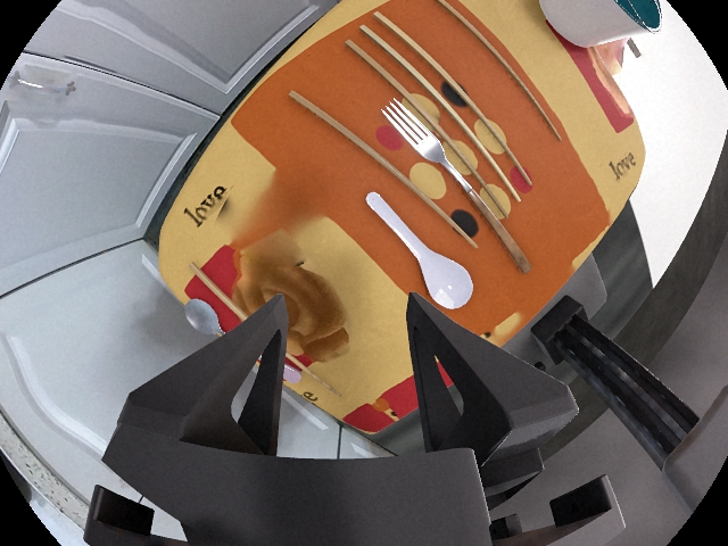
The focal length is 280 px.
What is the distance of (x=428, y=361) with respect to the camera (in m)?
0.10

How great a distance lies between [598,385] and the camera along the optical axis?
1.392 ft

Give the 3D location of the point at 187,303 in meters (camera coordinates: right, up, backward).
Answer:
(-0.203, -0.035, -0.277)

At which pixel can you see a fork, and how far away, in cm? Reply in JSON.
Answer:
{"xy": [436, 151], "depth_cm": 23.4}

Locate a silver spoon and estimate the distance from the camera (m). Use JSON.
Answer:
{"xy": [197, 309], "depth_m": 0.284}

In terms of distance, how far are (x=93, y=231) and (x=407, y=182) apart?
2.289ft

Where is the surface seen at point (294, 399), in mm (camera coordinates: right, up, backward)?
(-222, -402, -810)

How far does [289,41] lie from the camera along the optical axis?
523 mm

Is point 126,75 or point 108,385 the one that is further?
point 108,385

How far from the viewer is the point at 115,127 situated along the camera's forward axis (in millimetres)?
310

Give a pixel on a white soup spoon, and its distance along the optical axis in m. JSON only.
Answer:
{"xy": [453, 291], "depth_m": 0.272}

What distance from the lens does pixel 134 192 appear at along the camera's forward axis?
504 millimetres

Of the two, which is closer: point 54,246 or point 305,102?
point 305,102

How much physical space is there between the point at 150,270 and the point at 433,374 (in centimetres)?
84.7

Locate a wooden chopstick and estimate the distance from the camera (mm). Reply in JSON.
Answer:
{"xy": [193, 266], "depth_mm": 263}

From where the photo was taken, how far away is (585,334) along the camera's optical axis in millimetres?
541

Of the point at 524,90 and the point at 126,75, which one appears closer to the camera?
the point at 524,90

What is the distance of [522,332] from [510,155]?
640mm

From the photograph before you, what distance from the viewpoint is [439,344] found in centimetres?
7.7

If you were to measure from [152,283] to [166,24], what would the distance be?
25.25 inches

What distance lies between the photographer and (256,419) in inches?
3.38
